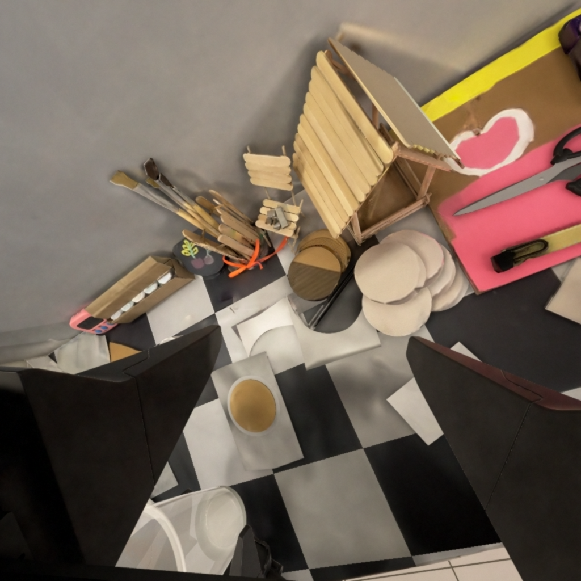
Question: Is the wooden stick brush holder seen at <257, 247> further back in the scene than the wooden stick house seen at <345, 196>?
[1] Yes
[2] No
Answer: 1

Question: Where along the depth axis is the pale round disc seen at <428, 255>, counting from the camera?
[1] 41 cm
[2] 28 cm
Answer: 2

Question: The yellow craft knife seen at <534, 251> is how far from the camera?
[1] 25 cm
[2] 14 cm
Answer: 1

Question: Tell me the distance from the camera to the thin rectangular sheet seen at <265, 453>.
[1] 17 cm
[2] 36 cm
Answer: 2

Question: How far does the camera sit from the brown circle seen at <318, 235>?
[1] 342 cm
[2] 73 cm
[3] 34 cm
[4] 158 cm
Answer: 3

